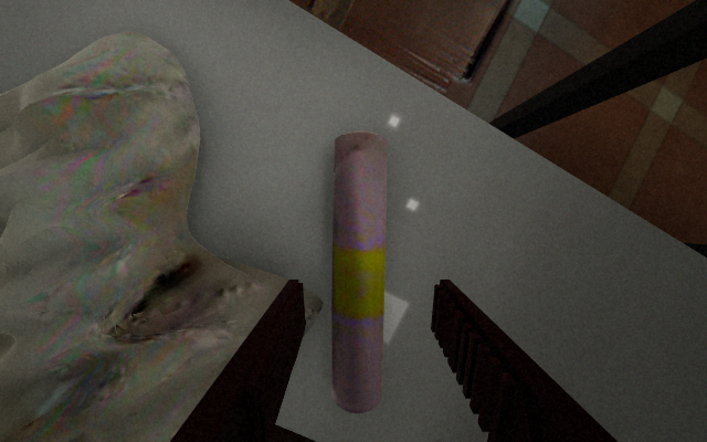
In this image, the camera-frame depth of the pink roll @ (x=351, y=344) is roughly 11.4 cm.
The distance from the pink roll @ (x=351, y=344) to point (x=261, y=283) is 6.1 cm.
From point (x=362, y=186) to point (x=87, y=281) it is 12.4 cm.
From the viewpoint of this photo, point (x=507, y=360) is 4.8 cm away.
